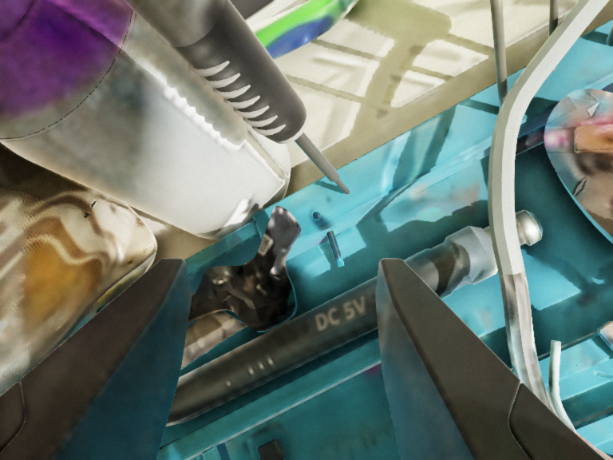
1. Which way should I jog the tool to line it up with the black soldering pen at (190, 402), left or right?
left
2. Am I, at my fingertips, closer than 2 cm to the screwdriver?
no
3. In this wrist-cam shot, is the spot at (225, 164) on the left or the right side of the fingers?
left
4. How deep is the spot at (225, 164) relative to the fingertips, in the gripper's pointing direction?
3.5 cm
